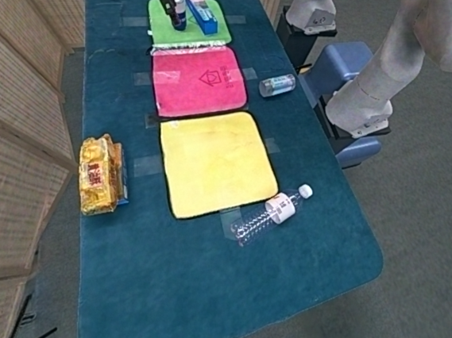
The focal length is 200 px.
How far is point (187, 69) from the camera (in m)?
0.677
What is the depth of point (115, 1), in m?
0.765
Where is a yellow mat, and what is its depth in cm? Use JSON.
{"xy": [233, 153], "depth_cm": 57.5}
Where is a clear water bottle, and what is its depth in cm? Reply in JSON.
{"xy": [283, 205], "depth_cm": 47.6}
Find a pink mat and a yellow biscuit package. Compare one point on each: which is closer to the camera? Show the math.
Pink mat: at (191, 74), depth ≈ 67.0 cm
Yellow biscuit package: at (93, 179), depth ≈ 42.0 cm
Depths: 42.0 < 67.0
Answer: yellow biscuit package
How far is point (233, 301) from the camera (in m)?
0.435
